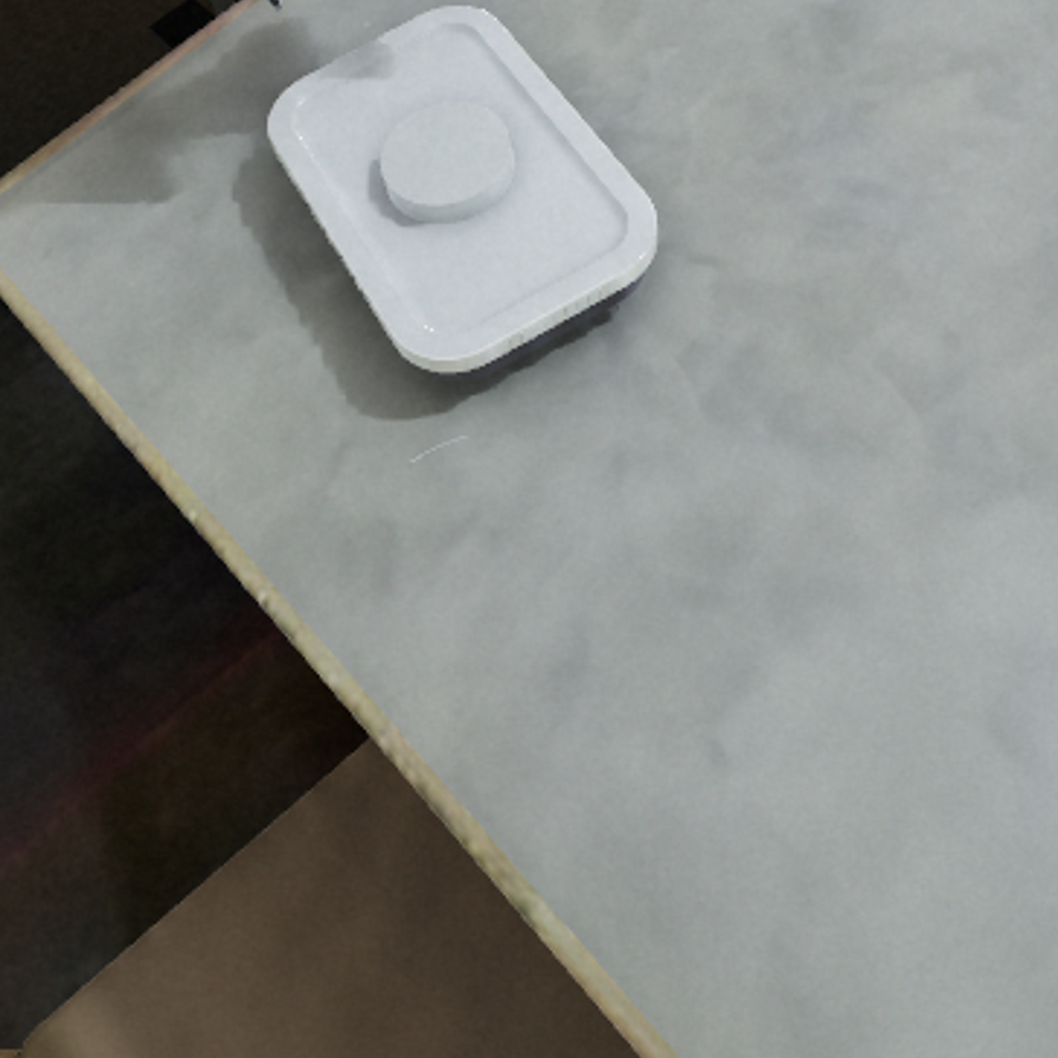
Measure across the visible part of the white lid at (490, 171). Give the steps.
Actual span ≈ 10.6 cm
Edges: (343, 263), (578, 116)
Span in pixels = √((578 − 343)² + (263 − 116)²) = 277 px
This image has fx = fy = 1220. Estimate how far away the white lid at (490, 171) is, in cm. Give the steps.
Depth = focal length × actual span / span in pixels = 1220 × 10.6 / 277 = 46.7 cm
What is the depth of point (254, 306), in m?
0.49
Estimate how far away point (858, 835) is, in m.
0.35
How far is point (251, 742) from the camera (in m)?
1.20
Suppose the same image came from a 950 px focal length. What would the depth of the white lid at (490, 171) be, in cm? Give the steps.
Depth = focal length × actual span / span in pixels = 950 × 10.6 / 277 = 36.4 cm
